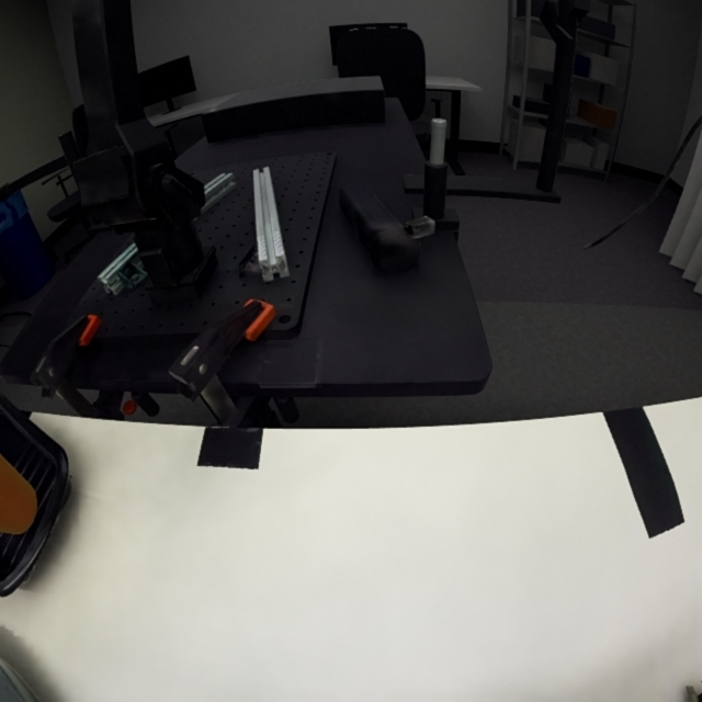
Is the surface at (x=69, y=160) less than 7 inches from the camera? Answer yes or no. no
Going by depth from the camera, is the black elongated block at (x=358, y=199) the nearer one relative to the surface at (x=622, y=403)? Answer yes or no. yes
I want the one farther from the camera, the surface at (x=333, y=439) or the surface at (x=548, y=529). the surface at (x=333, y=439)
Checking: how far is the black elongated block at (x=358, y=199) from the surface at (x=335, y=493) in inches? No need to be exact. around 13 inches
how far away is the surface at (x=453, y=293) from the surface at (x=548, y=529)
Give it in inches. No need to be exact. around 9 inches
Find the distance between the surface at (x=253, y=412) and the camera. Give it in inches. No need to be exact. around 13 inches
How much distance separates the camera from the surface at (x=453, y=293) in inches? No need to be exact. around 13 inches
